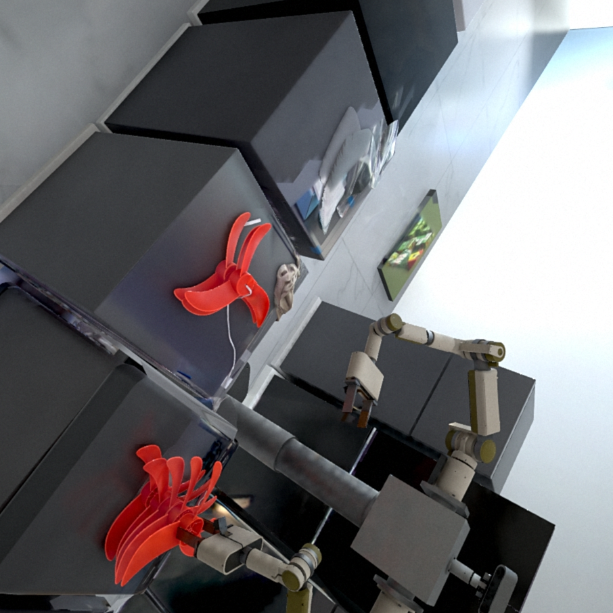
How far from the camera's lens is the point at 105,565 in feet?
3.78

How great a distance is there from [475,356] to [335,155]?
837 mm

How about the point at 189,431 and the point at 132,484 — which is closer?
the point at 132,484

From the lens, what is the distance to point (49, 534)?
0.96 m

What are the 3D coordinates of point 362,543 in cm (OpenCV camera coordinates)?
(18.3, 77.0, 142.8)

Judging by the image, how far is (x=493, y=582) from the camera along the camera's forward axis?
4.199ft

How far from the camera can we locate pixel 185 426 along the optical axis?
121.7 centimetres

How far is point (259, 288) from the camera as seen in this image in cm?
132.0

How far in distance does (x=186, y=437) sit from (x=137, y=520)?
237mm

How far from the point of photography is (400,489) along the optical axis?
148.2 centimetres

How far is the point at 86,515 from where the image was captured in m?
1.03

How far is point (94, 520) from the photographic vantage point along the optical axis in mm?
1059

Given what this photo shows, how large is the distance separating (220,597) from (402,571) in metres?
1.52

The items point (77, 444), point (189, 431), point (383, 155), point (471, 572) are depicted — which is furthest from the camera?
point (383, 155)

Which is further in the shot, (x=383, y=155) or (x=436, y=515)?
(x=383, y=155)

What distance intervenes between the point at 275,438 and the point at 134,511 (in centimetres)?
69.7

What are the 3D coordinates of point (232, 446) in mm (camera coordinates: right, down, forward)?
(-248, 466, 1461)
